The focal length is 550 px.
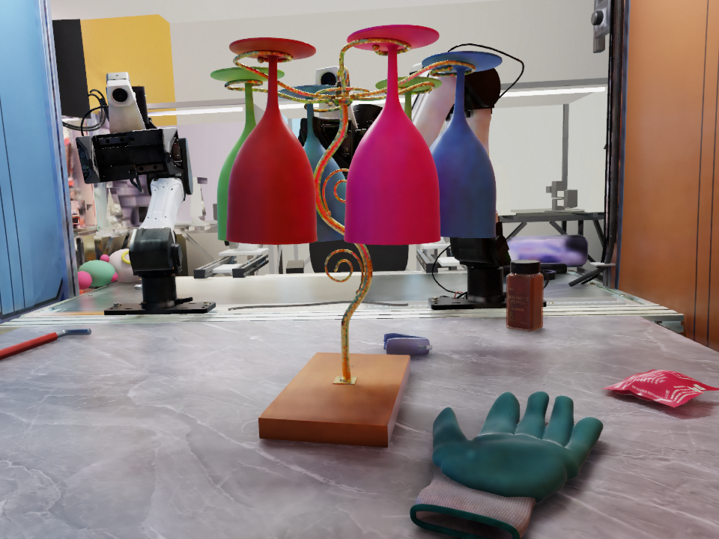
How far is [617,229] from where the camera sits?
1.211 metres

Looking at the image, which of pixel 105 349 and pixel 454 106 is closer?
pixel 454 106

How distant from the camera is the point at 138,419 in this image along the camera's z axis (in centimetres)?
55.1

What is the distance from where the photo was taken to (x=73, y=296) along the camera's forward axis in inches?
50.51

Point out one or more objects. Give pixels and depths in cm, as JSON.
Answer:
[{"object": "teal green glove", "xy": [487, 499], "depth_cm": 37.5}, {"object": "wine glass rack", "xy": [343, 396], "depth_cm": 55.1}, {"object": "red wine glass", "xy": [255, 211], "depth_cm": 45.7}, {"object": "pink wine glass", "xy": [396, 183], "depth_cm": 43.4}, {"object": "reddish-brown spice jar", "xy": [521, 314], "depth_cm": 86.5}]

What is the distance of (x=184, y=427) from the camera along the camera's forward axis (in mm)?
532

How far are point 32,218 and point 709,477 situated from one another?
1.223m

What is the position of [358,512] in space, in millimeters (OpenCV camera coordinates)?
(-1, 170, 387)

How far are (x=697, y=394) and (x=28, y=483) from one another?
1.993 feet

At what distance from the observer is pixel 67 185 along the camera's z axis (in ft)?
4.162

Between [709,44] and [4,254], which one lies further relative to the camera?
[4,254]

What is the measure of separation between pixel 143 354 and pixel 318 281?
2.109ft

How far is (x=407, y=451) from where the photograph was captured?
1.562 feet

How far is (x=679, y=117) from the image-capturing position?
3.157 feet

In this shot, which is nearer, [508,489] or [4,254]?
[508,489]

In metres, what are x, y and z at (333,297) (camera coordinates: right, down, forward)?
(-0.057, 0.061, 1.196)

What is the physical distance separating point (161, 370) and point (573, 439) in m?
0.500

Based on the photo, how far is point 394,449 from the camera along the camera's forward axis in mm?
479
